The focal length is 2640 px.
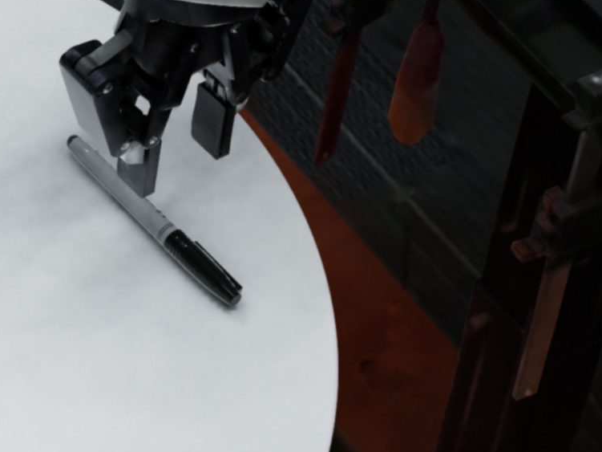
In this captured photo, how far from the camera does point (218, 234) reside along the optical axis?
136.4 cm

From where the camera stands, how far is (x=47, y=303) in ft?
4.321

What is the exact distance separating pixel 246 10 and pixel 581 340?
1.945 feet

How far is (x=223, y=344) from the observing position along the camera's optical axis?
131.4 cm

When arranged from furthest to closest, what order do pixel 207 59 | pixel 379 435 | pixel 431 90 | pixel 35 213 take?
pixel 379 435
pixel 431 90
pixel 35 213
pixel 207 59

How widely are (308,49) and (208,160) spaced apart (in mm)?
1156

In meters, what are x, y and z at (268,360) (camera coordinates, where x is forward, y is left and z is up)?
(1.312, 0.016, -0.066)

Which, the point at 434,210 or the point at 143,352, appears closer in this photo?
the point at 143,352

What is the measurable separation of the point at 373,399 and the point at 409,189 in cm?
25.7

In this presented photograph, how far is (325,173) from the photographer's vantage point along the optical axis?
7.989 feet

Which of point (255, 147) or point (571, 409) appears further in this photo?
point (571, 409)

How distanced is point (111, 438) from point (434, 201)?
1.190 meters

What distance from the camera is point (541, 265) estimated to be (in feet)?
5.519

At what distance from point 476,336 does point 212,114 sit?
20.36 inches

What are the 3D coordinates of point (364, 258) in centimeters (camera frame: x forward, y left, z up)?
(236.8, -5.7, -2.9)

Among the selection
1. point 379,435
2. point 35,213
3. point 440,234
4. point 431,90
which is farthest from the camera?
point 440,234

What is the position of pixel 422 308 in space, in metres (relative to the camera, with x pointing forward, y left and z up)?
(2.337, -0.108, -0.073)

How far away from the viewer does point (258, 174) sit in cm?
139.8

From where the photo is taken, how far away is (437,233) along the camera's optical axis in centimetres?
240.2

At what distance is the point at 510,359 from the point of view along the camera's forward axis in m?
1.754

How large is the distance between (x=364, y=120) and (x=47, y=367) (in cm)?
122.7

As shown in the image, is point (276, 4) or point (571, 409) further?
point (571, 409)

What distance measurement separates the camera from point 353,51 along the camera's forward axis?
161.7 cm
